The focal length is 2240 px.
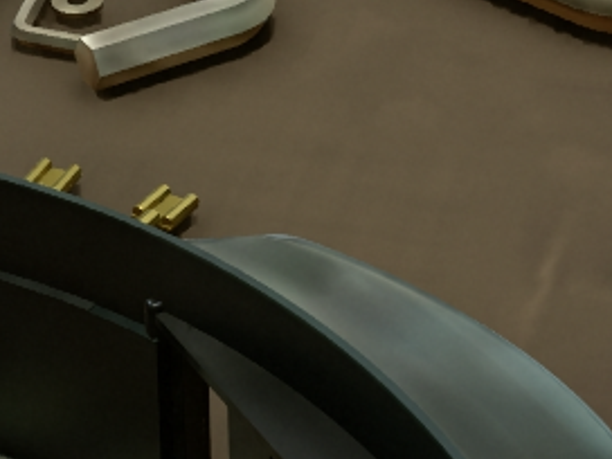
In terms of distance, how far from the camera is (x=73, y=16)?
38.5 cm

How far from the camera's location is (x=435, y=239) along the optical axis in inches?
13.13

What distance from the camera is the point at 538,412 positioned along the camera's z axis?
23.4 cm

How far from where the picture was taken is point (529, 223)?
1.105ft

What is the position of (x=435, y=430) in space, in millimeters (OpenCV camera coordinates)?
(13, 20, 225)

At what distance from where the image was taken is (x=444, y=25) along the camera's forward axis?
0.385 metres

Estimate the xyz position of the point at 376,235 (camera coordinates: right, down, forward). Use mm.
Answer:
(11, 1, 334)

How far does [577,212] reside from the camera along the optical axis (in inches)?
13.36

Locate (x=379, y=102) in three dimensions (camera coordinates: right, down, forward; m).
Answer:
(0.012, -0.021, 0.365)

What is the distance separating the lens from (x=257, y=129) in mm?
359

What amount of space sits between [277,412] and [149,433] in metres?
0.030

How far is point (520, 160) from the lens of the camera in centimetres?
35.1

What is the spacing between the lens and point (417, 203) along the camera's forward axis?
1.120ft
